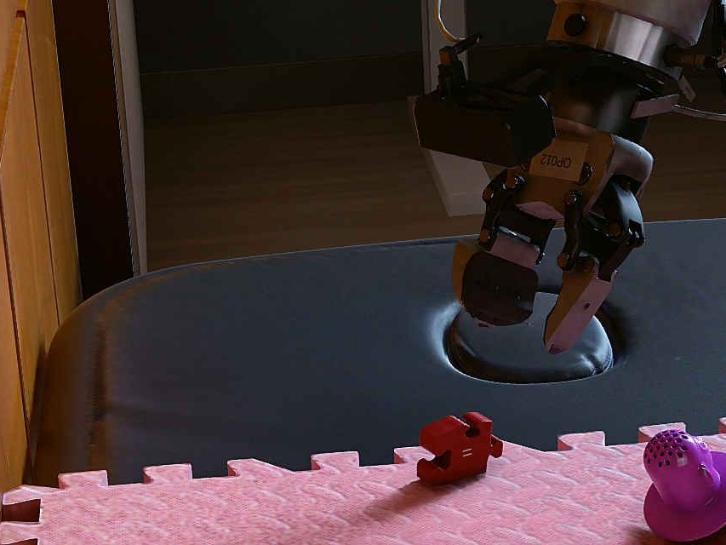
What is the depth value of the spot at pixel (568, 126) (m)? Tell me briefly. The depth is 1.16 meters.
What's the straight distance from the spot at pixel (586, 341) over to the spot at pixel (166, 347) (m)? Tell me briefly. I'd say 0.28 meters.
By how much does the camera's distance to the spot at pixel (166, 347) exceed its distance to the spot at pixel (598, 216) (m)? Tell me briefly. Close to 0.28 meters.
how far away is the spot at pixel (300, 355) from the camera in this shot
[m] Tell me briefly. Looks like 1.42 meters.
